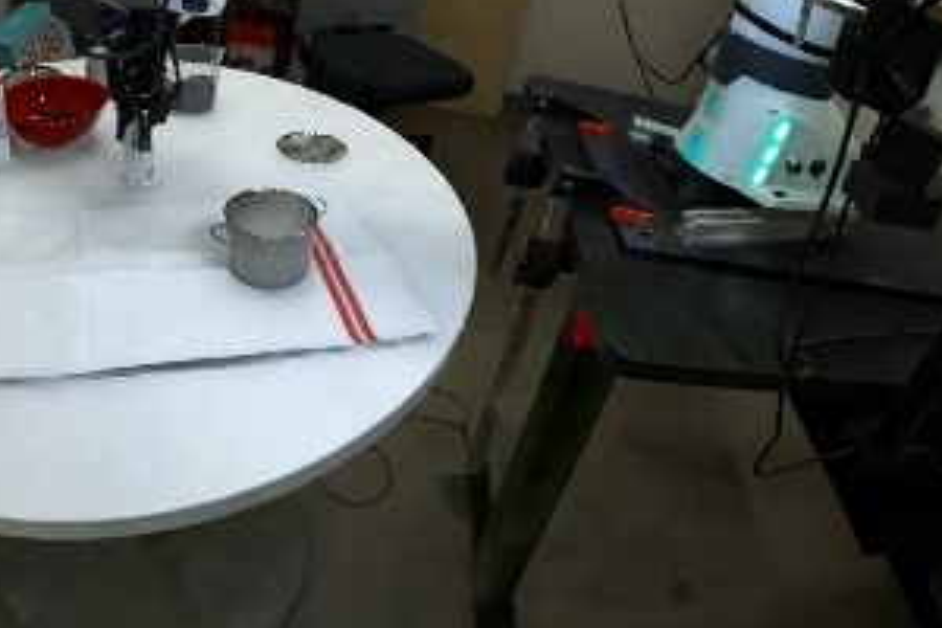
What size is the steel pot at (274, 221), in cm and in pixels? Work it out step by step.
Physical size ≈ 8.7 cm
Opposite edges: (226, 238), (313, 238)
Apparent size = 313 − 226 = 87 px
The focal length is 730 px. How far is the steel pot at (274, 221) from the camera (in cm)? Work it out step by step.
Distance = focal length × physical size ÷ apparent size = 730 × 8.7 ÷ 87 = 73.0 cm
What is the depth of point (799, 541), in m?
1.442
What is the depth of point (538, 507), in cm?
98.9
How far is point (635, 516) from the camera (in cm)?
145.0
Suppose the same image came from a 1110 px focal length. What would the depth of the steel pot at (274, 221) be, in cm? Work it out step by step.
Distance = focal length × physical size ÷ apparent size = 1110 × 8.7 ÷ 87 = 111.0 cm
